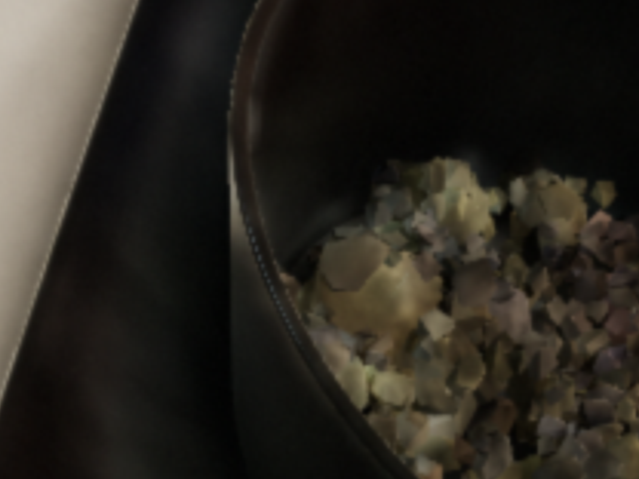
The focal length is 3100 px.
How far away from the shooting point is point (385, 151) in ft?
1.031

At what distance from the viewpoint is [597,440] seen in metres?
0.295

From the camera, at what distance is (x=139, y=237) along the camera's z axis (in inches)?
11.95

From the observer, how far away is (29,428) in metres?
0.280

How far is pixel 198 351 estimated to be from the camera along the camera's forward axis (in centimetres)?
30.2

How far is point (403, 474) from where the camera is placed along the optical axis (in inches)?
9.91

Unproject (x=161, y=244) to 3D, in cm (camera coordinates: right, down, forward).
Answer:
(-1.6, 0.0, 30.5)

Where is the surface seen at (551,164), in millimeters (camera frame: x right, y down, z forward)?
(24, -8, 321)

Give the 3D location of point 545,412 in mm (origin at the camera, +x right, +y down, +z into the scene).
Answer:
(22, 17, 296)

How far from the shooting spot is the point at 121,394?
0.292 m

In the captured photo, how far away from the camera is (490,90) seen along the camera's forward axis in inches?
12.39

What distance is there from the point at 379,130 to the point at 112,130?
2.7cm

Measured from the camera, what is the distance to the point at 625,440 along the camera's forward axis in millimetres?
295

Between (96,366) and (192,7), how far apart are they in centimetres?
4.8
